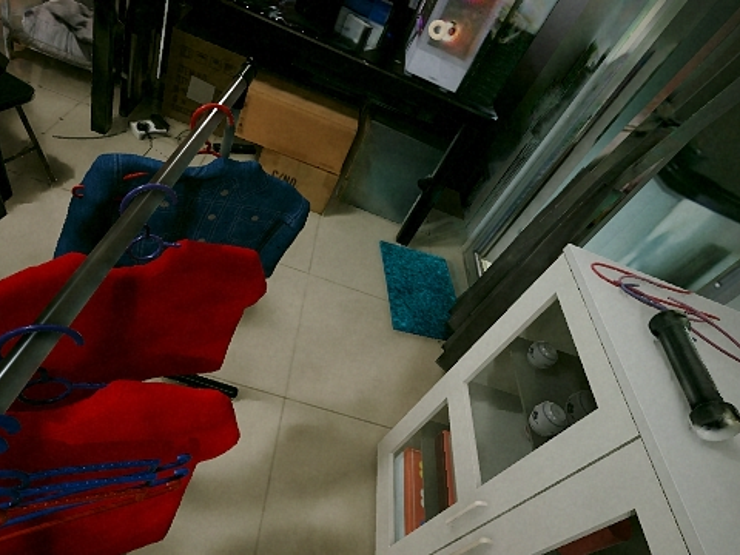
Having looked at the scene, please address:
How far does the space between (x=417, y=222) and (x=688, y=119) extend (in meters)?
1.198

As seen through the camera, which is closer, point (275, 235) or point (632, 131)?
point (275, 235)

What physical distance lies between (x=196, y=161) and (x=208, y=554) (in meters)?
1.624

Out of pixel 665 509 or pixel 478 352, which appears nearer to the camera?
pixel 665 509

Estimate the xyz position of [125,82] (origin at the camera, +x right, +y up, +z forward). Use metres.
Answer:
(-1.075, 0.857, 2.008)

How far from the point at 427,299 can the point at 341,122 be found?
84.1 centimetres

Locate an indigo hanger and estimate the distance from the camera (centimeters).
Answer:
(70,333), 36.4 centimeters

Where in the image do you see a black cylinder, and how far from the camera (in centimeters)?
[708, 398], 67.9 centimeters

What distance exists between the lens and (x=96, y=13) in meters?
1.658

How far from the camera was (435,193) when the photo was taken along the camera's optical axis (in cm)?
214.8

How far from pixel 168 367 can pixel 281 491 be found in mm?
676

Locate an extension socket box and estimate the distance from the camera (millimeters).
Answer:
(159, 130), 2109 millimeters

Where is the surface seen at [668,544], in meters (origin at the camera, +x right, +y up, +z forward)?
(0.351, -0.317, 0.585)

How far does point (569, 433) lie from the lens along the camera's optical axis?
78.3 centimetres

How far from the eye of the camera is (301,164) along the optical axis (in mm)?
2072

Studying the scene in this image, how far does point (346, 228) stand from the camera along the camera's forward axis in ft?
7.391

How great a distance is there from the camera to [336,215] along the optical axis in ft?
7.540

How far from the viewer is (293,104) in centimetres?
189.3

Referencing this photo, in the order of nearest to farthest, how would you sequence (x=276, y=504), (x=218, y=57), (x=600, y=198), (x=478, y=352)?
(x=478, y=352) → (x=276, y=504) → (x=600, y=198) → (x=218, y=57)

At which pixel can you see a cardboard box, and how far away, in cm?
(287,105), 188.4 cm

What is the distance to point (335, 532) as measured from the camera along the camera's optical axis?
50.72 inches
